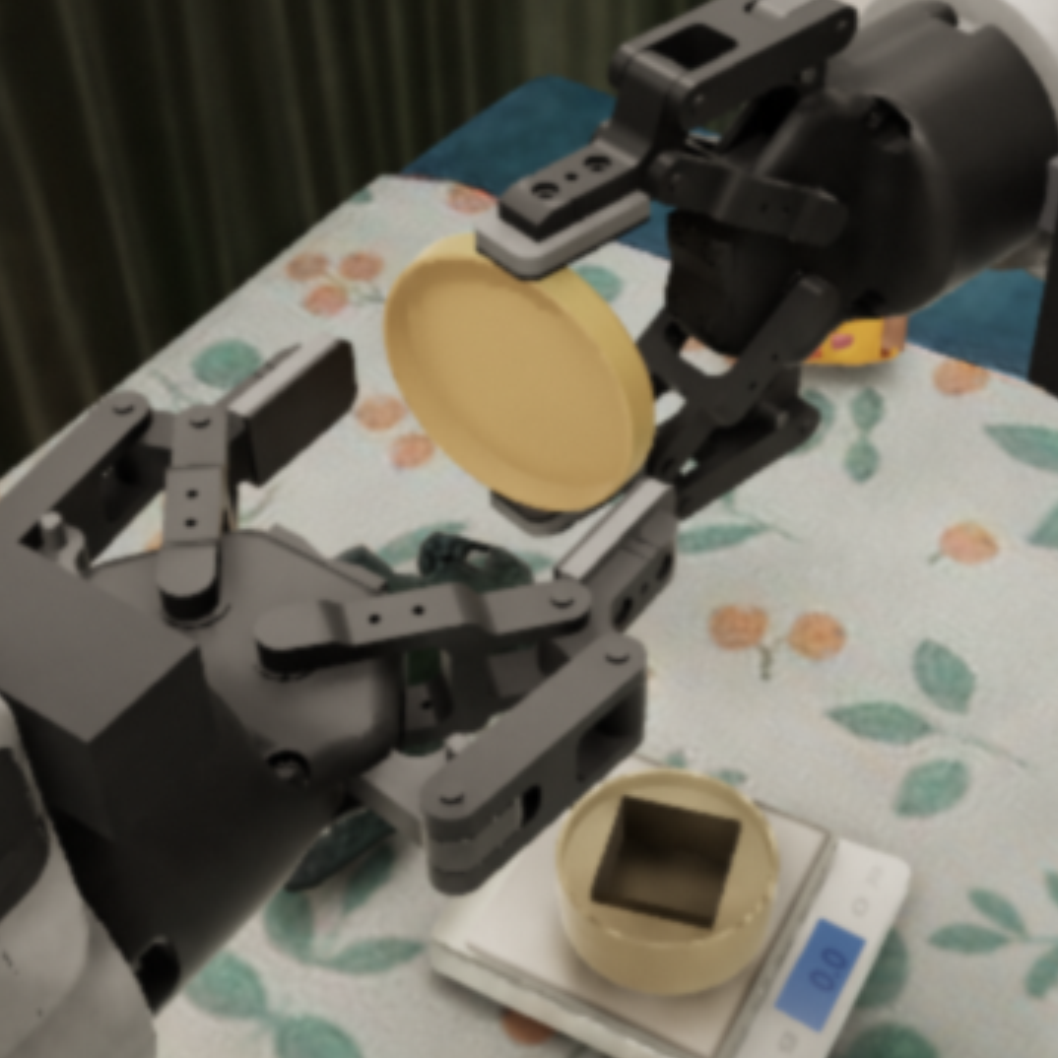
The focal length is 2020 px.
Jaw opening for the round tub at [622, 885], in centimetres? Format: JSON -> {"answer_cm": 6.6}
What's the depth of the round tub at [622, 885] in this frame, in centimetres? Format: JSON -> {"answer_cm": 63.3}
